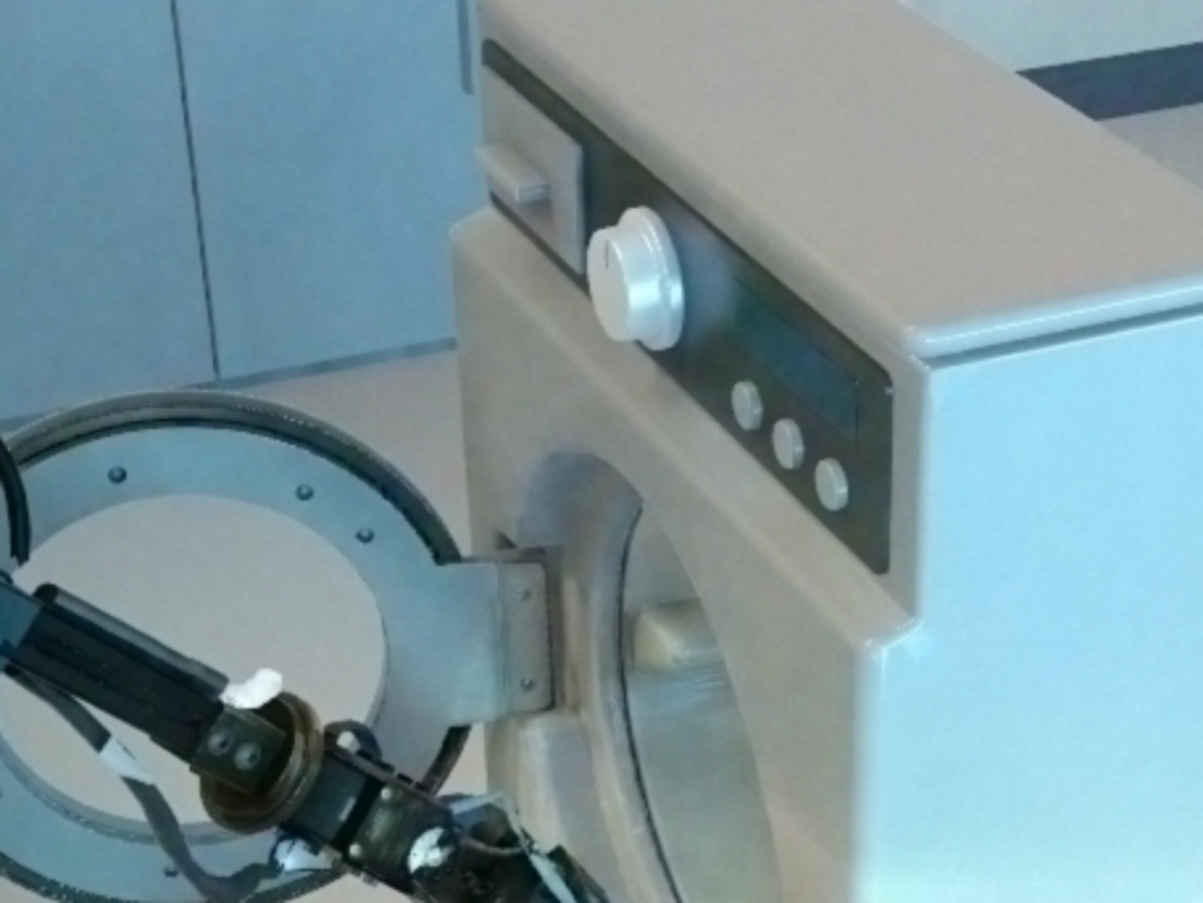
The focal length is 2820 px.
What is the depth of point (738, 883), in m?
1.226
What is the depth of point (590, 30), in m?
1.052
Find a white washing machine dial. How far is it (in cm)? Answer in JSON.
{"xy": [648, 277], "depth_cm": 97.2}
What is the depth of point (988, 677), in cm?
89.3
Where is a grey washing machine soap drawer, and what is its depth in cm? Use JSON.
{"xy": [522, 140], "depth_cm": 107.8}
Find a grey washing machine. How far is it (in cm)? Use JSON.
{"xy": [1004, 501], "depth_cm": 85.9}
